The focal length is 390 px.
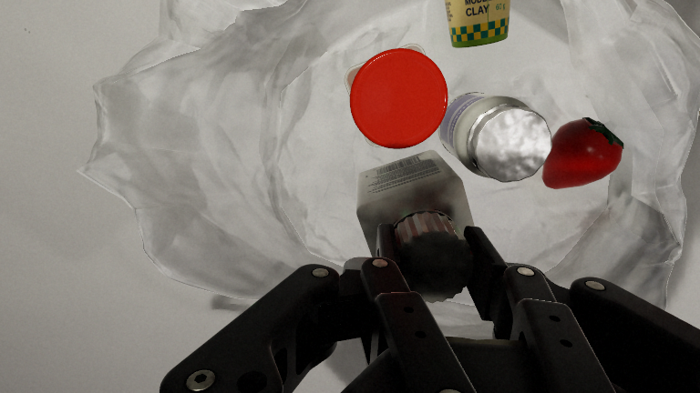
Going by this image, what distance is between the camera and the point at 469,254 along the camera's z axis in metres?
0.15

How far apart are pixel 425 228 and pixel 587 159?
15.3 centimetres

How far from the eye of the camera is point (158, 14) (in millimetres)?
265

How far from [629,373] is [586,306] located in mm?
23

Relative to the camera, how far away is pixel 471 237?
155mm

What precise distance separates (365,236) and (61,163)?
25.5cm

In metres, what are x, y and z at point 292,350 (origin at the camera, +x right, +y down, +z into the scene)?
(-0.015, 0.040, 0.102)

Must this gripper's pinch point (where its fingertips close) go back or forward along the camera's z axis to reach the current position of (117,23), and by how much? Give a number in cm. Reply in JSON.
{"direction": "forward", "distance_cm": 9.9}

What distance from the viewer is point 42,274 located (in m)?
0.33

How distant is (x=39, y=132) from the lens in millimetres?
292

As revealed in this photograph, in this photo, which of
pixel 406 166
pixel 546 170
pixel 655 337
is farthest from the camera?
pixel 546 170

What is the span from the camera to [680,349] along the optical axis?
3.66 inches

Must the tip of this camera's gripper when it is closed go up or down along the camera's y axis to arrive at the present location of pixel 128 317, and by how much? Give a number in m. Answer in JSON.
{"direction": "down", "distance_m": 0.085}

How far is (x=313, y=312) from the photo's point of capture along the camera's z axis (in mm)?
115

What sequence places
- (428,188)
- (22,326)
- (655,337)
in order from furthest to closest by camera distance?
1. (22,326)
2. (428,188)
3. (655,337)

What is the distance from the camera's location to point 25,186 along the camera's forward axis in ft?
1.00

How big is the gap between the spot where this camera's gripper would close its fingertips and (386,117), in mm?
59

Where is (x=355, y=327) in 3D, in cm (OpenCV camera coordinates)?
(0.2, 4.0, 11.9)

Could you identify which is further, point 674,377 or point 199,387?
point 674,377

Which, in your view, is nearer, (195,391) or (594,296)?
(195,391)

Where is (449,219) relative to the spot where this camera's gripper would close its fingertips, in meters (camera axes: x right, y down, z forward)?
(0.010, -0.011, -0.002)

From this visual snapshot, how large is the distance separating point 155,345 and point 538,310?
1.145 feet

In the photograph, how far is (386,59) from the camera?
16.6 centimetres

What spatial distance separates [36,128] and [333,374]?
309 millimetres

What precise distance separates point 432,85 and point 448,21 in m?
0.10

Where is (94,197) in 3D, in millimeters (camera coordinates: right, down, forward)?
(-201, 1, 307)

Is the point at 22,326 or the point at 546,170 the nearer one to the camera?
the point at 546,170
